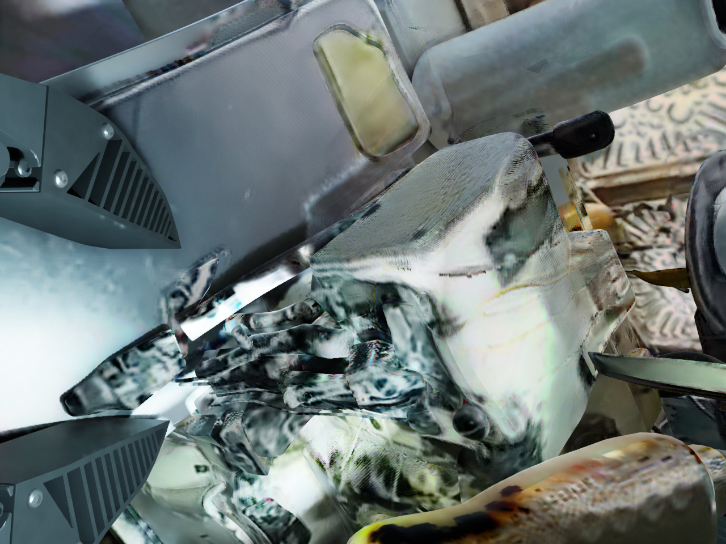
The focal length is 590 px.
Which of these is closer to the viewer: the long narrow bar at pixel column 702, row 378 or the yellowish panel at pixel column 387, row 132? Return JSON.
Answer: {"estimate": "long narrow bar"}
Can you see whether point column 565, row 357 or point column 561, row 85 is farther from the camera? Return JSON.
Answer: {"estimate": "point column 561, row 85"}
Looking at this photo, what's the depth of point column 88, row 187 in cm? Return JSON.
Answer: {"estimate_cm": 13.3}
How far into the scene is point column 324, row 417, counting from the camera in cm? Return JSON.
Answer: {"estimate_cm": 20.3}
What is the direct line distance between the yellowish panel at pixel column 387, row 132 and the long narrow bar at pixel column 702, row 378 in cm? Return JSON.
Answer: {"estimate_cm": 15.3}
Point column 461, row 43 is how far from point column 324, row 417 in cm? Return JSON.
Answer: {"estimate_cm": 25.0}
Measure how far point column 101, row 262 and point column 88, row 187 are from each other. Measure in cm. Return JSON.
Answer: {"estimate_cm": 5.3}
